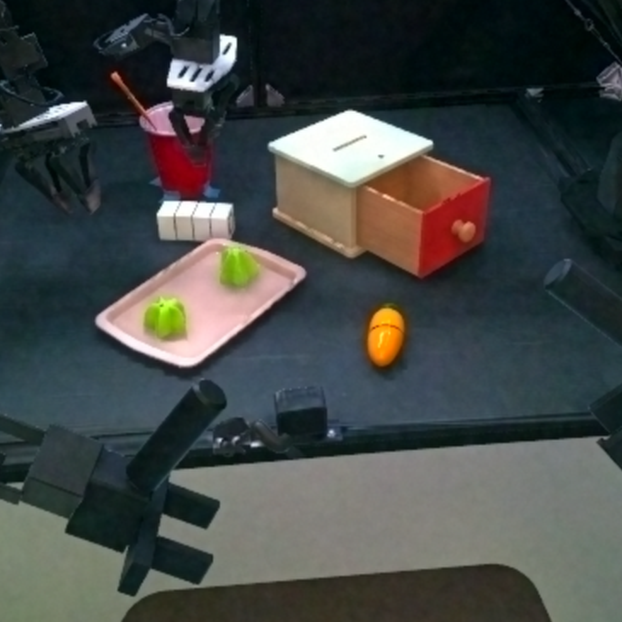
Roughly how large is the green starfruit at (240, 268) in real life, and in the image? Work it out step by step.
Physical span: about 4.5 cm
Edge pixels: (240, 249), (240, 287)
Span in the image = 287 - 249 = 38 px
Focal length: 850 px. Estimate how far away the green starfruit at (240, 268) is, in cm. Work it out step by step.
Distance from the camera = focal length * physical span / span in the image = 850 * 4.5 / 38 = 100.7 cm
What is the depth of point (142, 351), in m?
0.890
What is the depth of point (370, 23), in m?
1.353
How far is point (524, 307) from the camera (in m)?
0.949
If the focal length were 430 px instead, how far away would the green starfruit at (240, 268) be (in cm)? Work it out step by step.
Distance from the camera = focal length * physical span / span in the image = 430 * 4.5 / 38 = 50.9 cm
